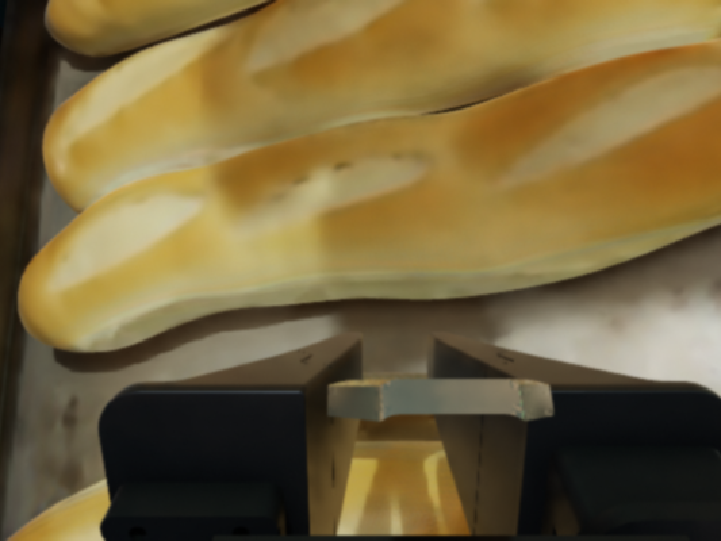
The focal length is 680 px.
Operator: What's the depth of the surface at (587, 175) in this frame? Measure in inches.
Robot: roughly 9.6 in
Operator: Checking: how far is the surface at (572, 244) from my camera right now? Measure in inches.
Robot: roughly 10.0 in
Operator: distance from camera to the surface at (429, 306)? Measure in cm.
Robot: roughly 30.3 cm
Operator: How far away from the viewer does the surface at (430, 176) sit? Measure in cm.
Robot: roughly 26.9 cm
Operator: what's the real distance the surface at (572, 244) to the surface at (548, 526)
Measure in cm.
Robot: roughly 17.3 cm
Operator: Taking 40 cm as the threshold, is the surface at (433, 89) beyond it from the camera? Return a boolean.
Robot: false
